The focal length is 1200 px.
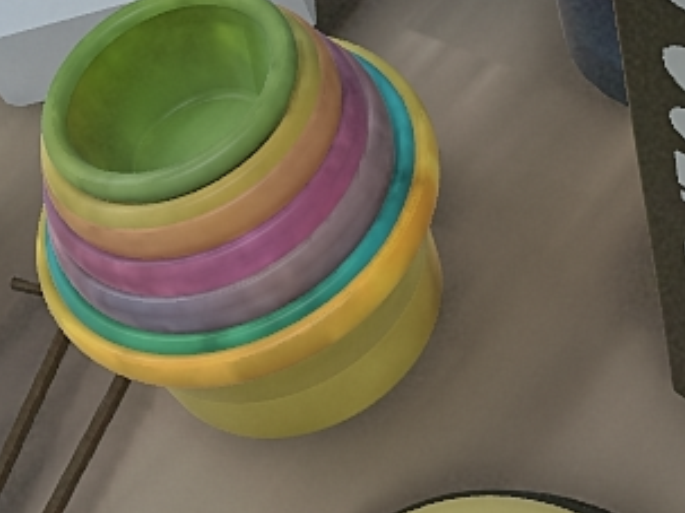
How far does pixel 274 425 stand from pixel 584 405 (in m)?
0.064

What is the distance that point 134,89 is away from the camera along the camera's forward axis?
24.0 centimetres

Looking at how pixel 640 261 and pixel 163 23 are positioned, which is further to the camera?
pixel 640 261

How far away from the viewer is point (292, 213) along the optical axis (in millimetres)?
212

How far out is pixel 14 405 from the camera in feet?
0.941

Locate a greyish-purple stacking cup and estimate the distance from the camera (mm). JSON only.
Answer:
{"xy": [204, 312], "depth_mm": 217}

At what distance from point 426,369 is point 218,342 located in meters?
0.057

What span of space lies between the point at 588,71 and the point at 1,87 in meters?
0.167

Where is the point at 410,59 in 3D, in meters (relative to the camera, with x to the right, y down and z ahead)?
(0.018, -0.051, 0.315)

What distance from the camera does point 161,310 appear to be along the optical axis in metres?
0.218

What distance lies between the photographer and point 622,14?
158mm

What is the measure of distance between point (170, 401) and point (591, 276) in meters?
0.098

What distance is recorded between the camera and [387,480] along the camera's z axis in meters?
0.245

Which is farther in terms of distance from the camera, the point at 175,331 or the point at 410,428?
the point at 410,428

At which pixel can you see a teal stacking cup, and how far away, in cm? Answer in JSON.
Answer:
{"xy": [283, 322], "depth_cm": 21.7}

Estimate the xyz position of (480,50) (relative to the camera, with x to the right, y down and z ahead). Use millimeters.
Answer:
(35, -52, 309)

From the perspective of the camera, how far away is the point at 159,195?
8.17 inches

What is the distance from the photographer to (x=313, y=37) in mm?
225

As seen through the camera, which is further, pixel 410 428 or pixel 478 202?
pixel 478 202
